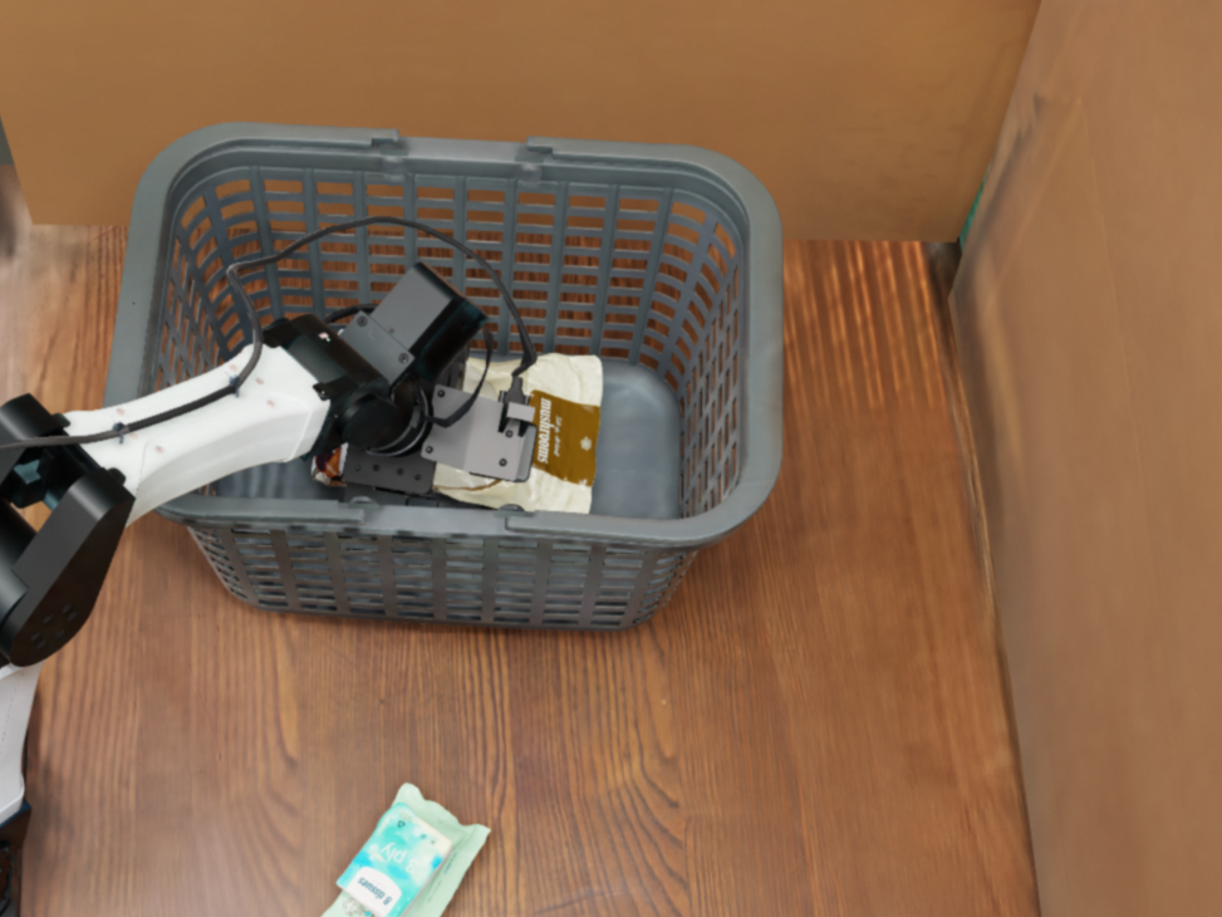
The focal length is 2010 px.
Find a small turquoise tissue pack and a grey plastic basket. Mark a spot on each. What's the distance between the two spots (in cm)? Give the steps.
Small turquoise tissue pack: at (418, 857), depth ≈ 143.2 cm
Grey plastic basket: at (388, 549), depth ≈ 136.8 cm
Gap in the image plane ≈ 21.8 cm
Depth gap = 143.2 − 136.8 = 6.4 cm
Straight-line distance = √(gap in the image plane² + depth gap²) = √(21.8² + 6.4²) = 22.7 cm
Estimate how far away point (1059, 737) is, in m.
1.405
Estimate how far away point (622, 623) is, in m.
1.493
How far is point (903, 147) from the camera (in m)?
1.565
